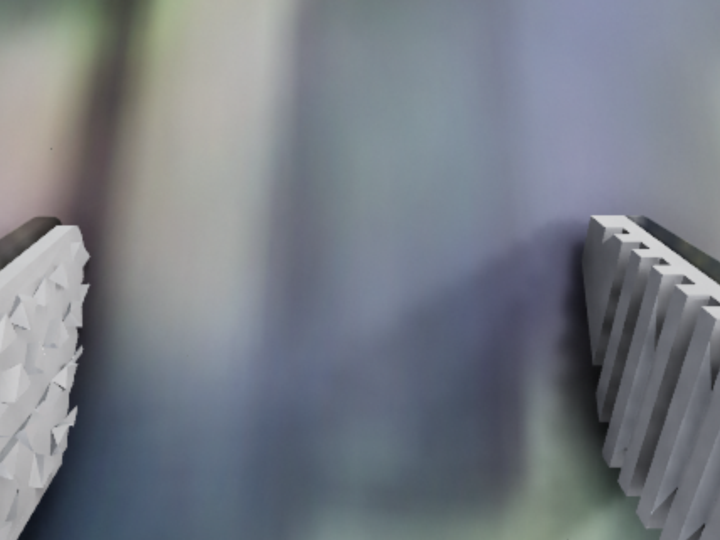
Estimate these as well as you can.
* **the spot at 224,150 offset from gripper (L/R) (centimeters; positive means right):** -1.5
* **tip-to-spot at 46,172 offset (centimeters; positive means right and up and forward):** -3.7, 1.6, 0.6
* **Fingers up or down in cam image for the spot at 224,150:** up
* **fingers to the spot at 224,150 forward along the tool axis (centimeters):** 0.9
